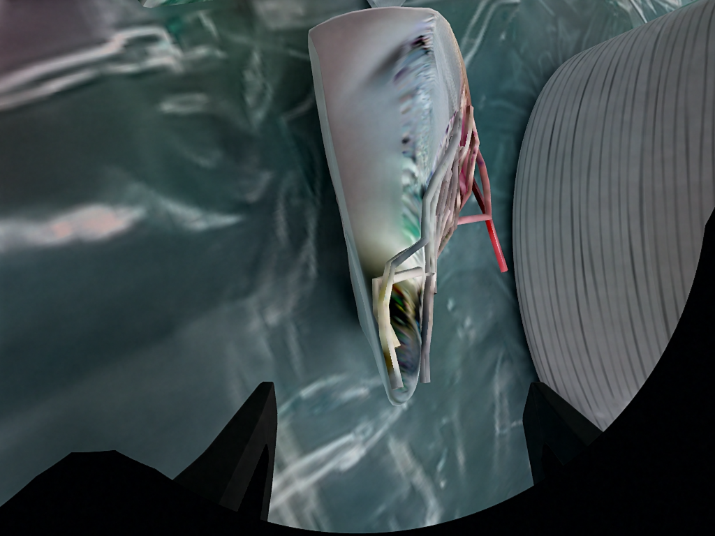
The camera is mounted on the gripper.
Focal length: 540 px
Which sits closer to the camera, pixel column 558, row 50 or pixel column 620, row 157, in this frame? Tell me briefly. Pixel column 620, row 157 sits closer.
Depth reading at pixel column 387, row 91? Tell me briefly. Depth: 19.1 cm.
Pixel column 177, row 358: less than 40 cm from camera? yes
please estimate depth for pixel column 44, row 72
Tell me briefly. Close to 17.4 cm.
